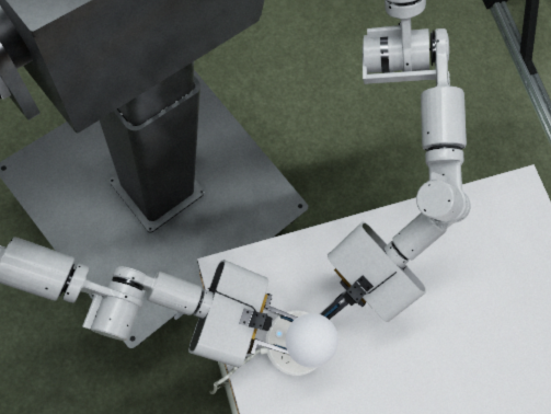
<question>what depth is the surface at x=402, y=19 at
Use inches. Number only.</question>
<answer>34.9</answer>
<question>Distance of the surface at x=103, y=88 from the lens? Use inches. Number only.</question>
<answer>26.3</answer>
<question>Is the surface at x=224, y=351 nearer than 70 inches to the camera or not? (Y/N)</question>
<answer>Y</answer>
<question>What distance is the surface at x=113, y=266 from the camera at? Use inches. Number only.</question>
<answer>55.0</answer>
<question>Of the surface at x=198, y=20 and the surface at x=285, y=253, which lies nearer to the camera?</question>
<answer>surface at x=198, y=20</answer>
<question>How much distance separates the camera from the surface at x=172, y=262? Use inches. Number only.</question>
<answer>55.9</answer>
